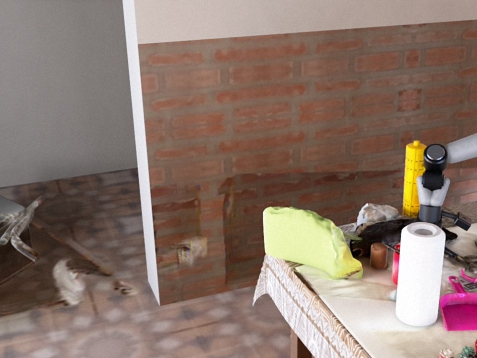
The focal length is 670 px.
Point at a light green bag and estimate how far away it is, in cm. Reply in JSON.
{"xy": [331, 251], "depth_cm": 175.0}
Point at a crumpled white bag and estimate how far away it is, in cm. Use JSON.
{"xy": [375, 217], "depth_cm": 193.9}
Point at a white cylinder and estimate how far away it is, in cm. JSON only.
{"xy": [421, 311], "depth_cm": 154.3}
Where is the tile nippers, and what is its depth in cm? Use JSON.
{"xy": [475, 261], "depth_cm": 181.8}
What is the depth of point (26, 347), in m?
2.78
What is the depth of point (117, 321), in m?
2.96
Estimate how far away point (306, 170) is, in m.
3.12
